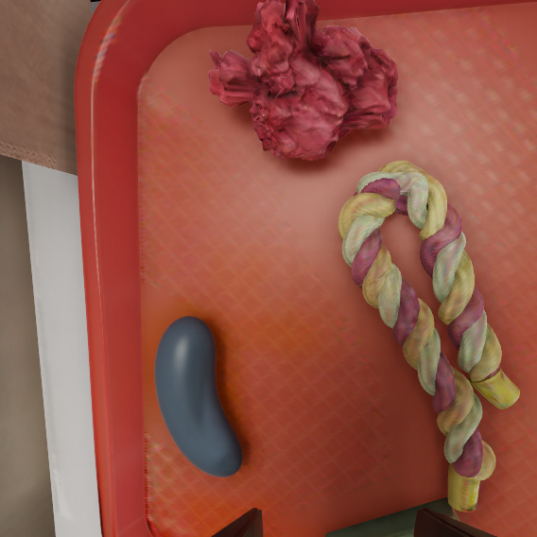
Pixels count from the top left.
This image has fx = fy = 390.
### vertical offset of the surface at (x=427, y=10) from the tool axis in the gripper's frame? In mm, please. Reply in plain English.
For the arm to point straight at the surface at (x=427, y=10), its up/down shift in the gripper's frame is 144 millimetres up.

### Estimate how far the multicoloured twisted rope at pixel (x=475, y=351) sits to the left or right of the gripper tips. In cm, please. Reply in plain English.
To line the gripper up with the multicoloured twisted rope at pixel (x=475, y=351), it needs to move 5.5 centimetres right.

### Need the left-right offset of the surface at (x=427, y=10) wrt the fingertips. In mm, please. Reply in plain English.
The sideways correction needed to align the end effector with the surface at (x=427, y=10) is 36 millimetres right.

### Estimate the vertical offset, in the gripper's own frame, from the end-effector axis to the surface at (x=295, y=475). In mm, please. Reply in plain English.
The up/down move of the end effector in its own frame that lines it up with the surface at (x=295, y=475) is 44 millimetres down.

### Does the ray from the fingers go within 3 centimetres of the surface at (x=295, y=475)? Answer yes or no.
no

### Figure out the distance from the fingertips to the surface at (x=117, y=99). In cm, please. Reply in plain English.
The distance separating the surface at (x=117, y=99) from the fingertips is 17.9 centimetres.

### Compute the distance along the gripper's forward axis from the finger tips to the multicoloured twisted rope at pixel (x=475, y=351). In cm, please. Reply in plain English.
The remaining forward travel before the fingers are even with the multicoloured twisted rope at pixel (x=475, y=351) is 5.1 centimetres.

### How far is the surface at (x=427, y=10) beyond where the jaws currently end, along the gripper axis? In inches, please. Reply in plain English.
In the gripper's forward direction, the gap from the tips to the surface at (x=427, y=10) measures 4.0 inches.

